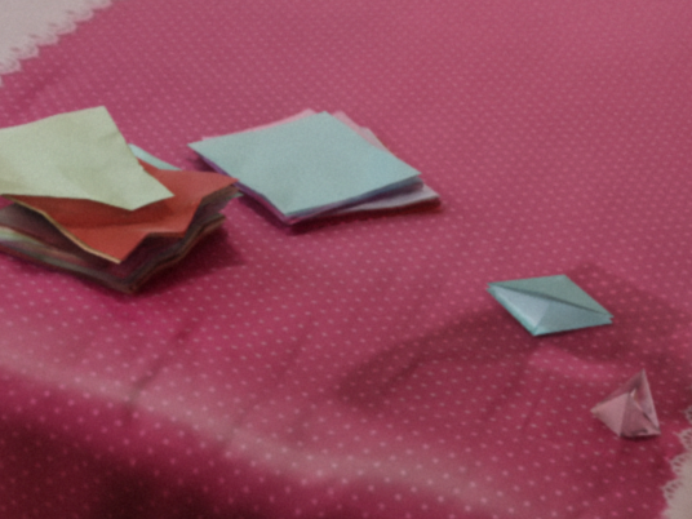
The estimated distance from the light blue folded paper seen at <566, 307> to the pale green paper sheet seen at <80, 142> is 0.40 metres.
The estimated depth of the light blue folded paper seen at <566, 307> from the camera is 1.61 metres.
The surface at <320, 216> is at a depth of 1.68 metres.
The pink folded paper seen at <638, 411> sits 1.44 metres from the camera.
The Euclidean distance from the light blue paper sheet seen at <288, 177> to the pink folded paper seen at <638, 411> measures 0.41 metres.
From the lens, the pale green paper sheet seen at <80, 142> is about 1.63 metres away.
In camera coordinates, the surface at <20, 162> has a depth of 1.59 metres.
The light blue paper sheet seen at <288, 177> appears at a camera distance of 1.72 metres.
